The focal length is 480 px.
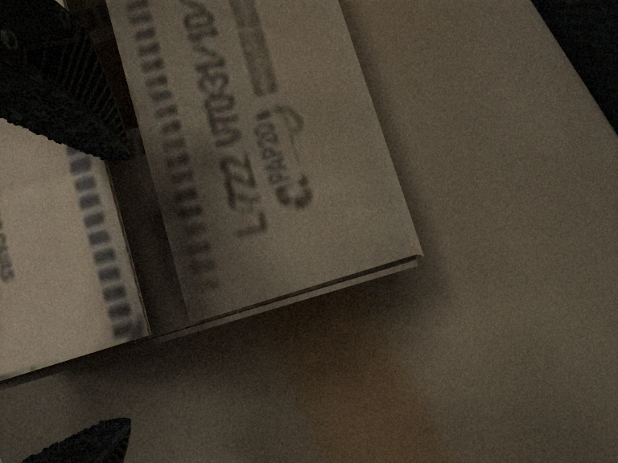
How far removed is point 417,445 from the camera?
25.7 centimetres

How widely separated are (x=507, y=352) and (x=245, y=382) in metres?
0.145

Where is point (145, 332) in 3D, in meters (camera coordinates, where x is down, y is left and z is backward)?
(0.037, 0.059, -0.172)

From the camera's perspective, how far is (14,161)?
0.188 m

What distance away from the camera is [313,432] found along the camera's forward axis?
26.0 cm

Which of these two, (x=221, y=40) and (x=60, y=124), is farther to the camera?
(x=221, y=40)

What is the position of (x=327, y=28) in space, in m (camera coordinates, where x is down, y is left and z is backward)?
(-0.086, -0.008, -0.202)

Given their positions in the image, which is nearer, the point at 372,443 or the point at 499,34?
the point at 372,443

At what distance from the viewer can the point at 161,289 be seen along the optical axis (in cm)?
19.7

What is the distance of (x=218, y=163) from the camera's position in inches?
7.80

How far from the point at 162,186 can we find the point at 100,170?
0.026 meters

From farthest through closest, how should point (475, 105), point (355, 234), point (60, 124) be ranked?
1. point (475, 105)
2. point (355, 234)
3. point (60, 124)

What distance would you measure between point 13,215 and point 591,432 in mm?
298

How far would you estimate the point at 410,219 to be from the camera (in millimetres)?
191

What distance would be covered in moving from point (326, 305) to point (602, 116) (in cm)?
19.4

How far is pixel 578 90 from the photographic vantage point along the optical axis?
0.278 m

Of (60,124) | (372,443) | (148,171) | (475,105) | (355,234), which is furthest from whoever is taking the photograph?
(475,105)

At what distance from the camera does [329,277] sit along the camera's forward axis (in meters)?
0.190

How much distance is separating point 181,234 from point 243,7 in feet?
0.333

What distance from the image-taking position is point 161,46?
0.675 ft

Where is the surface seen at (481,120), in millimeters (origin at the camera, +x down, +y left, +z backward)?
(-65, -101, -279)

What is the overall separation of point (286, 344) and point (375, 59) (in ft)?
0.578

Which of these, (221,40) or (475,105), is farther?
(475,105)
